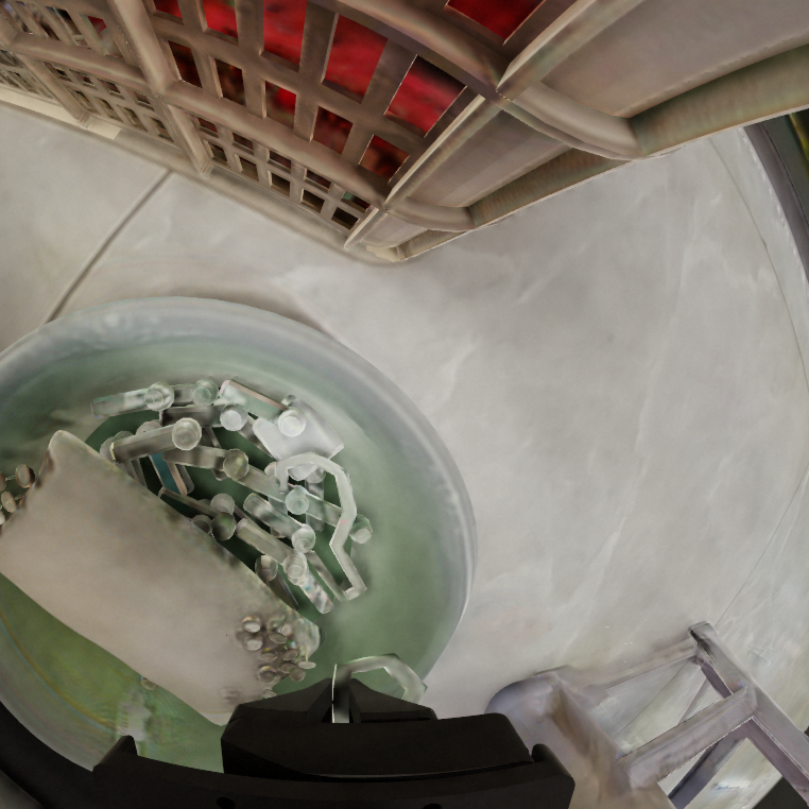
From where the picture was taken, the beige tapered slab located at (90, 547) is about 17 cm away.
Relative to the jaws and in their own frame, the hook located at (350, 511) is 0 cm to the right, 7 cm up and 7 cm forward.
The picture puts the knobbed block located at (291, 567) at a depth of 23 cm.
Aiming the tool tip at the beige tapered slab without moving forward requires 12 cm to the left and 5 cm up.
In the gripper's camera frame, the direction toward the knobbed block located at (291, 567) is up.
With respect to the fingers, the knobbed block located at (291, 567) is located on the left.
